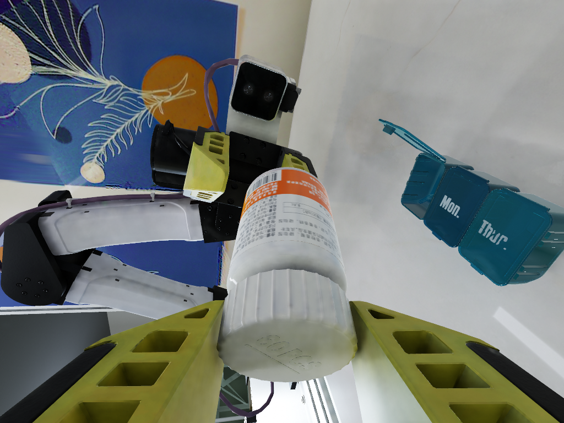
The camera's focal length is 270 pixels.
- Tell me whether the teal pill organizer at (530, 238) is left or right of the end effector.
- For the teal pill organizer, it's right.
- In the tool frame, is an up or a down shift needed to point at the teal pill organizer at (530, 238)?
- Go up.
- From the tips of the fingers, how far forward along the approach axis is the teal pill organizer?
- 0.023 m or so.
